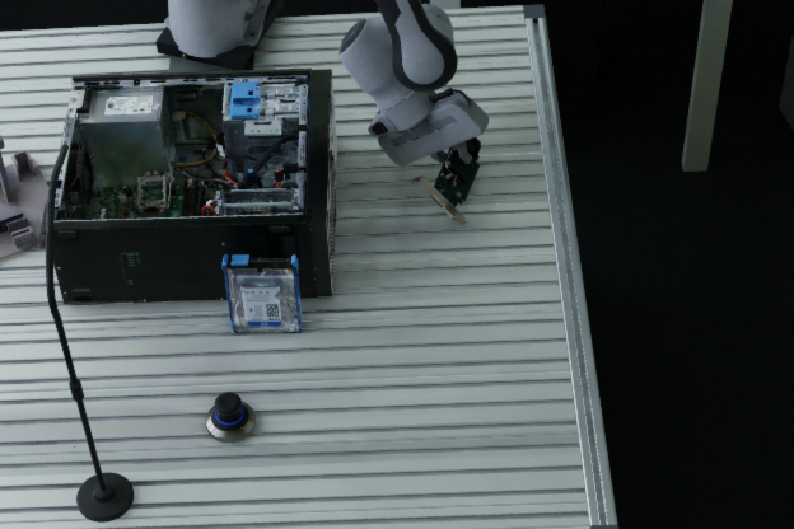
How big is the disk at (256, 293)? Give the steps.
Physical span ≈ 11.7 cm
Opposite edges: (226, 293), (299, 293)
Apparent span = 299 - 226 = 73 px
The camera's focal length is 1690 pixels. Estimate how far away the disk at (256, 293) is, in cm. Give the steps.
Distance from the camera = focal length * physical span / apparent span = 1690 * 11.7 / 73 = 270.9 cm
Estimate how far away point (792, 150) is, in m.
3.986
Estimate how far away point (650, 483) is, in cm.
337.4
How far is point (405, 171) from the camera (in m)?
2.886
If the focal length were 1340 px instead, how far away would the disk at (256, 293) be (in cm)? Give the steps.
Distance from the camera = focal length * physical span / apparent span = 1340 * 11.7 / 73 = 214.8 cm
